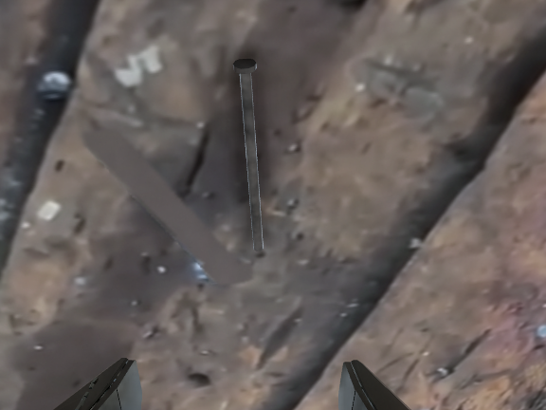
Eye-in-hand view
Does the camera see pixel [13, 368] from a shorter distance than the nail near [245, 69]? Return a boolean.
false
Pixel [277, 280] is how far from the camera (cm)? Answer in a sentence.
Pixel [277, 280] appears at a camera distance of 17.4 cm.
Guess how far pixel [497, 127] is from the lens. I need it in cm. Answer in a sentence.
The z-distance from the camera to pixel [497, 127] is 15.1 cm.
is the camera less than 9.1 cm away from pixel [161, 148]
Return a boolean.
false
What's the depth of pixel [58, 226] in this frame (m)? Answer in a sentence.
The z-distance from the camera to pixel [58, 226] is 0.162 m.
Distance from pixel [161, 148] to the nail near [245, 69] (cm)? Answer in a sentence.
A string stretched from the nail near [245, 69] to pixel [161, 148] would measure 2.4 cm.
